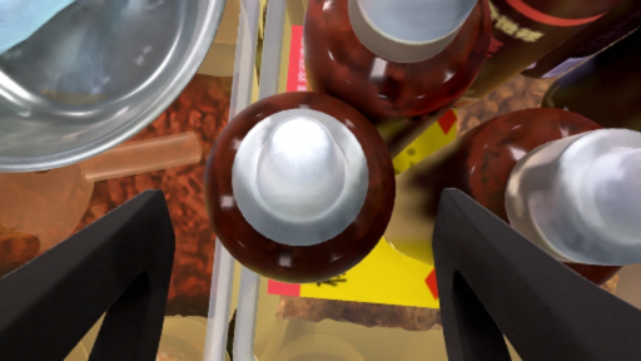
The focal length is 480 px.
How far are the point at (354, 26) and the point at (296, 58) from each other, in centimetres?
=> 16.9
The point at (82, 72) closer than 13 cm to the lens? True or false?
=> false
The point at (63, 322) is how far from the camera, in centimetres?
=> 5.5
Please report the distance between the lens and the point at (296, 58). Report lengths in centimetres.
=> 27.6
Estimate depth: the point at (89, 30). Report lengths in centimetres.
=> 27.3
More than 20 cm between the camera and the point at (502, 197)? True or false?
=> false
